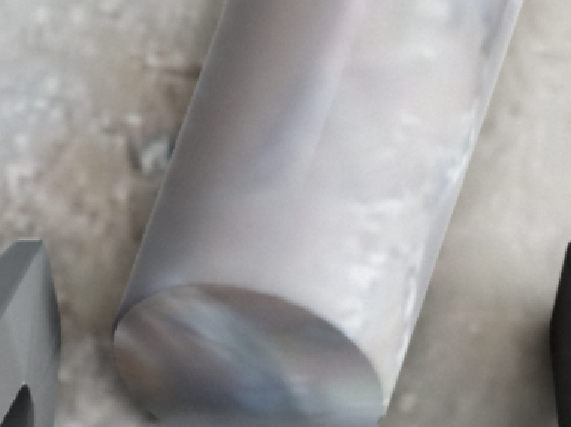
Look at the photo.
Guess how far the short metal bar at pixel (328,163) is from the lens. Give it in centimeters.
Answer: Roughly 10.1 cm
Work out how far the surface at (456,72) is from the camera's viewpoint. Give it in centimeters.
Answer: Roughly 10.5 cm
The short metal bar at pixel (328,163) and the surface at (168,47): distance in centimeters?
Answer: Roughly 3.5 cm
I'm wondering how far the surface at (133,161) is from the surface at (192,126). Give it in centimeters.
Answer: Roughly 2.0 cm
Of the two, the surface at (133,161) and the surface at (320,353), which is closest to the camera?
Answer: The surface at (320,353)
